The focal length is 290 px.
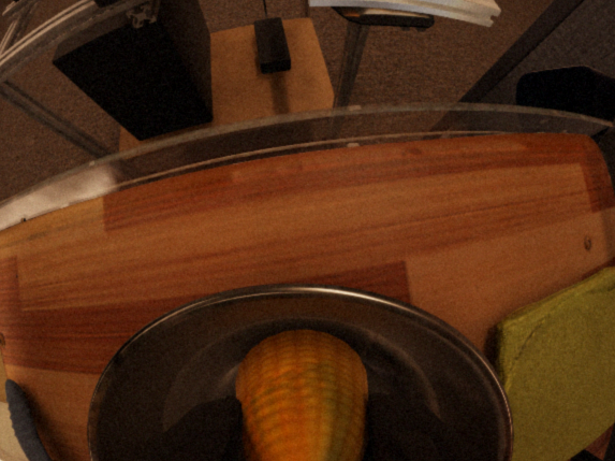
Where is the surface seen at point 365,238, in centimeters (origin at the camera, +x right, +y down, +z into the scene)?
(2.1, 0.3, 10.1)

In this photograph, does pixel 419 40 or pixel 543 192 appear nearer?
pixel 543 192

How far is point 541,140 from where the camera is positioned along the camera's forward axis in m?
0.112

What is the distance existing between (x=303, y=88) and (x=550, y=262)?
0.505 metres

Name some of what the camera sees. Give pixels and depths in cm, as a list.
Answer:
- blue handled spoon (16, 404): 7.1 cm
- yellow corn (291, 431): 4.4 cm

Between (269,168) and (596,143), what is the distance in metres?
0.209

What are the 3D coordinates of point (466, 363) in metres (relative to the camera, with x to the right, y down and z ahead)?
(0.037, 0.030, 0.054)

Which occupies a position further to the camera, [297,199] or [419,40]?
[419,40]

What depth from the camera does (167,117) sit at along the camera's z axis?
426mm

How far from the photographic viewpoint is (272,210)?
102 mm

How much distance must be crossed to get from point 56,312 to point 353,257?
13.4 cm

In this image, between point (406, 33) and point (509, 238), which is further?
point (406, 33)

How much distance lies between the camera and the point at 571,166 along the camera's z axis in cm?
11.1

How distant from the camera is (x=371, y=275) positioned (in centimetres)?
9.9

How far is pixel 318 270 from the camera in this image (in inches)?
3.90

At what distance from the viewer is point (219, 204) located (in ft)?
0.333

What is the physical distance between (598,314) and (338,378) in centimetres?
14.6

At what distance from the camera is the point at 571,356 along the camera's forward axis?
87 millimetres
